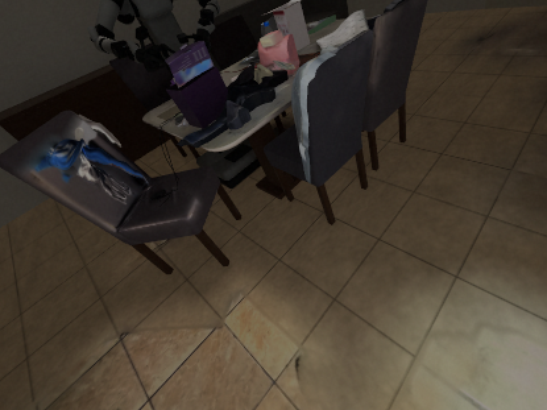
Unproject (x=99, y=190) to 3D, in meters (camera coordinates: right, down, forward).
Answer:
(-0.862, -0.081, 1.535)

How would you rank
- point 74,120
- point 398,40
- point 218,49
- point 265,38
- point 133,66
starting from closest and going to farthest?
point 398,40 → point 265,38 → point 74,120 → point 218,49 → point 133,66

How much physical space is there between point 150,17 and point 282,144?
100.5 centimetres

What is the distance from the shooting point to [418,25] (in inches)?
51.07

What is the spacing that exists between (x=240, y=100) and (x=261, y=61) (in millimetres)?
462

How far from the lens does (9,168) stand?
1.285 meters

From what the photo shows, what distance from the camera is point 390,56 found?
4.193 feet

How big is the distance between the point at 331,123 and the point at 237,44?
1.645m

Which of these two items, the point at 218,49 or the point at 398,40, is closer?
the point at 398,40

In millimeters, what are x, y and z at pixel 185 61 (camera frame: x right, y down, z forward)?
(-350, -585, 1138)

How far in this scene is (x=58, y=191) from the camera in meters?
1.385

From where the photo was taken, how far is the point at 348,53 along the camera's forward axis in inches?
38.72

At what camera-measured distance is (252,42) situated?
2.407m

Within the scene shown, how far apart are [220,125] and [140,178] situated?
0.815m

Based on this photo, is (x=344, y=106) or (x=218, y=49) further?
(x=218, y=49)

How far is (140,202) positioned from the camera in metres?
1.665

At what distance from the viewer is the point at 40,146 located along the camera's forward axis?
1.380 metres

